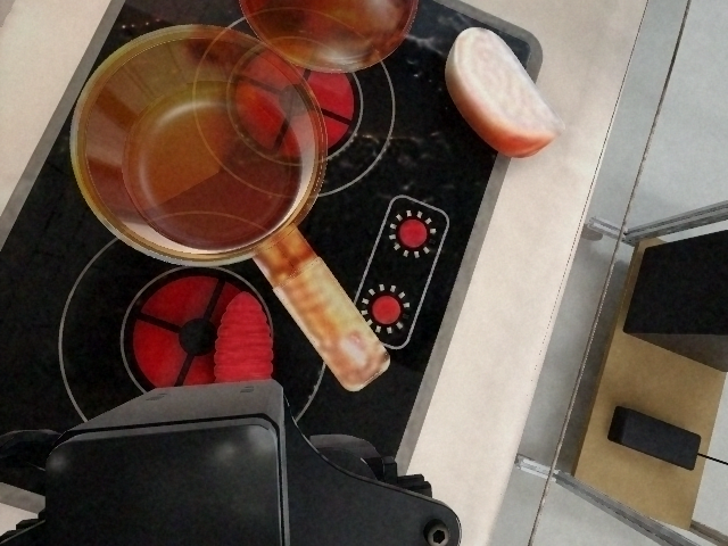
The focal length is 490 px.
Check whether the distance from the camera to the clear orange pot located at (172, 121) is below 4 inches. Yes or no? No.
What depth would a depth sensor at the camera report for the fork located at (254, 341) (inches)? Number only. 7.6
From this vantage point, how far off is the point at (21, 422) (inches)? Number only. 7.5
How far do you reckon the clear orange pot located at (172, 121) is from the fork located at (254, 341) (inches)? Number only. 4.0
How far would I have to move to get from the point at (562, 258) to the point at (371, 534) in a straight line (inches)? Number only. 6.9
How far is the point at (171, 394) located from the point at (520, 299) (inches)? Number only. 7.0
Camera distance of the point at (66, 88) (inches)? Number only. 8.2
